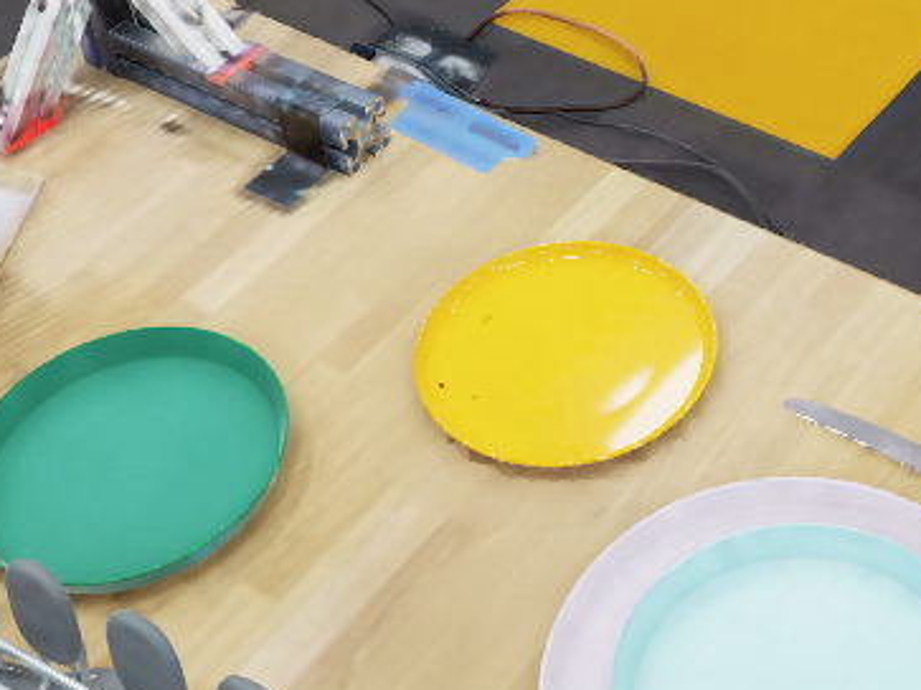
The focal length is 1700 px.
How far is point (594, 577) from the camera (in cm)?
86.0
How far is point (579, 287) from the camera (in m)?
1.033
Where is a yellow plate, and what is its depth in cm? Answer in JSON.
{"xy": [529, 371], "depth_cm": 98.4}
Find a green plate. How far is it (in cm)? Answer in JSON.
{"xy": [82, 478], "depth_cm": 95.3}
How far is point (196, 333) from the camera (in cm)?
100.8
